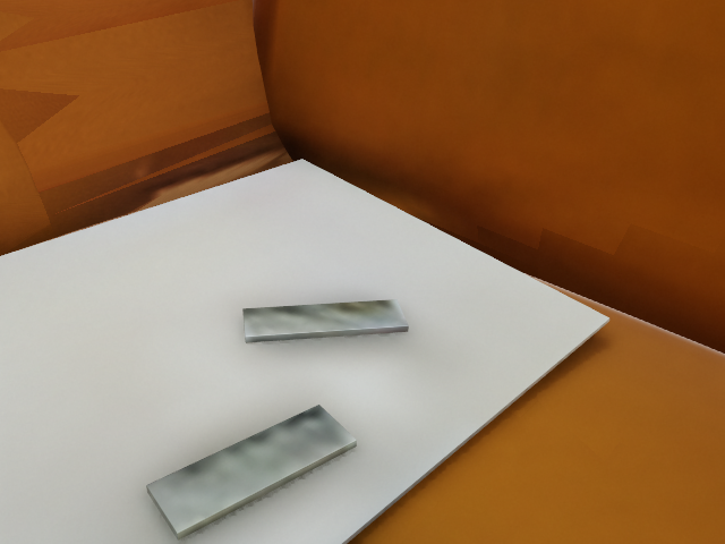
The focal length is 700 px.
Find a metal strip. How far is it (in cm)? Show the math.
Position in the image: (300, 442)
Edge pixels: (161, 513), (339, 423)
Apparent span = √((339 − 161)² + (513 − 423)²) = 199 px
True span ≈ 5.9 cm
Depth = focal length × true span / apparent span = 700 × 5.9 / 199 = 20.8 cm
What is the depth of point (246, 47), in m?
0.433
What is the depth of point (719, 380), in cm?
27.4
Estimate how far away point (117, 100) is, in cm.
37.3
